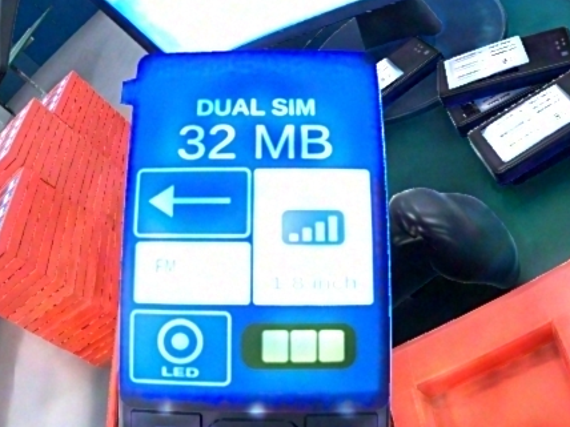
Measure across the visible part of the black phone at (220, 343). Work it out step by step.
True span ~ 4.6 cm
Endpoints: (118, 343), (391, 343)
Apparent span = 391 - 118 = 273 px
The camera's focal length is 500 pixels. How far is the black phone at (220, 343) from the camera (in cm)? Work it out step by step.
Distance = focal length * true span / apparent span = 500 * 4.6 / 273 = 8.4 cm
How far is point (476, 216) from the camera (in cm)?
26.0
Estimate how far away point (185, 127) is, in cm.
8.8
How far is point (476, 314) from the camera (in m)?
0.185
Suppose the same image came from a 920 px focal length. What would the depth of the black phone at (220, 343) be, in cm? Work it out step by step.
Distance = focal length * true span / apparent span = 920 * 4.6 / 273 = 15.5 cm
